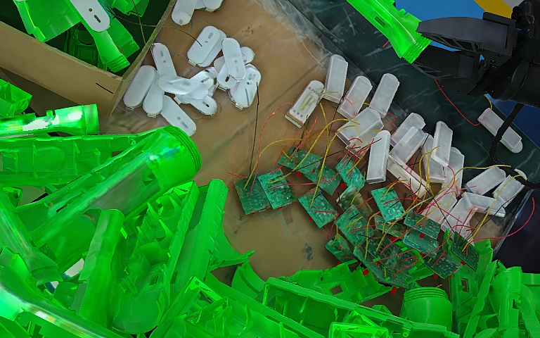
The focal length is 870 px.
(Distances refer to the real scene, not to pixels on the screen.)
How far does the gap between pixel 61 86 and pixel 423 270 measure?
0.392 m

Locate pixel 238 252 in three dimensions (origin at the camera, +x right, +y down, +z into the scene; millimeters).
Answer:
(-30, 77, 806)

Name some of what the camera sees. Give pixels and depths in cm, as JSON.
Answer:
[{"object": "switch cover", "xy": [185, 124], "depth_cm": 84.1}]

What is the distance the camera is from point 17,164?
75.6 centimetres

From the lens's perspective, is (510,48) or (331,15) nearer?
(510,48)

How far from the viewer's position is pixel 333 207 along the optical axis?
0.850 meters

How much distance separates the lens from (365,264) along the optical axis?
31.75 inches

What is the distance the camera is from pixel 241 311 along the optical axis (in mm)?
636

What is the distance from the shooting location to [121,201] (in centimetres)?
72.8

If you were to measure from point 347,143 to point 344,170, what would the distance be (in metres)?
0.036

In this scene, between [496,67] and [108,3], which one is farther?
[496,67]

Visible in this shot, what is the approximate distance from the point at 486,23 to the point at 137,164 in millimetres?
357

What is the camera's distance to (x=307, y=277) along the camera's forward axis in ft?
2.652

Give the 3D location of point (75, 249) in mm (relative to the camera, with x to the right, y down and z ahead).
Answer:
(-158, 65, 706)

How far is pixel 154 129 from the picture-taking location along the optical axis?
30.82 inches

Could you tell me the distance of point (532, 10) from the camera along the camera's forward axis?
88.2 cm

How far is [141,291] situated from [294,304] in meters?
0.136

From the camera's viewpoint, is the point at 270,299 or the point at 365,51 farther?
the point at 365,51
